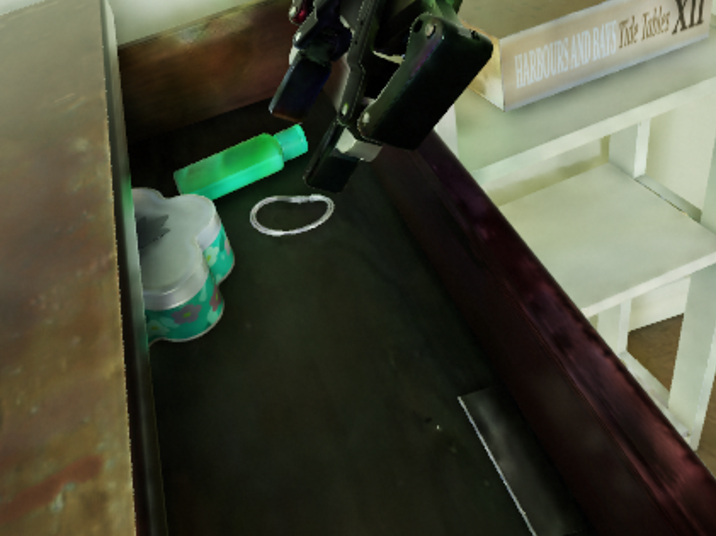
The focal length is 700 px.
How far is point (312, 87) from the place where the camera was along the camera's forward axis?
0.38 meters

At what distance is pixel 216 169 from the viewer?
498 mm

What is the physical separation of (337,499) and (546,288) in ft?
0.45

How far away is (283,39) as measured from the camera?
0.56 m

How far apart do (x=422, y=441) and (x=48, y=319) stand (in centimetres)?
18.5

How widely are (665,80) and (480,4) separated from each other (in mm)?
166

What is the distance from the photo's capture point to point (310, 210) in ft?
1.58

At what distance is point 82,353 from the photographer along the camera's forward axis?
0.26 m

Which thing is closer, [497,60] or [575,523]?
[575,523]

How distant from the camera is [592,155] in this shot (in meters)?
0.92

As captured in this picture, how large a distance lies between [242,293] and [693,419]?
0.76 m

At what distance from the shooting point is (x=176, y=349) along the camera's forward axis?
41.1cm

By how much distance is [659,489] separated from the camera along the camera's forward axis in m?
0.24

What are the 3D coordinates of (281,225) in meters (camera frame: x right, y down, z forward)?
(-0.054, -0.030, 0.476)

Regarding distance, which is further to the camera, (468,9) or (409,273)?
(468,9)

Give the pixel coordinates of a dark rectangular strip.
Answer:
[560,516]

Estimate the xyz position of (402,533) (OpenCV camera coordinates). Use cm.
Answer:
(1.8, 11.6, 32.0)

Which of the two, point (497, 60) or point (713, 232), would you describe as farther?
point (713, 232)
